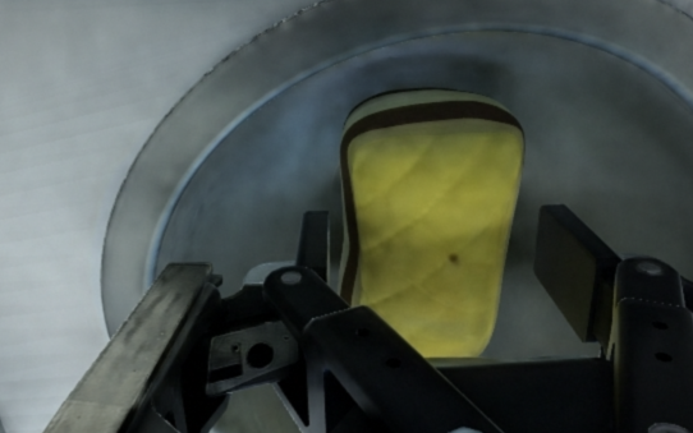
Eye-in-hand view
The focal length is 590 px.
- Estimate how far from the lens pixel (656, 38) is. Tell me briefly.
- About 11.1 centimeters from the camera.
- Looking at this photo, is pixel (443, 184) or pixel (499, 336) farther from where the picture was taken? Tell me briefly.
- Looks like pixel (499, 336).
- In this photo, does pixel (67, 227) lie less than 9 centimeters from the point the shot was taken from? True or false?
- false
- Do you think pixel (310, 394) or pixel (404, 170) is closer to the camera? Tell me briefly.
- Pixel (310, 394) is nearer.
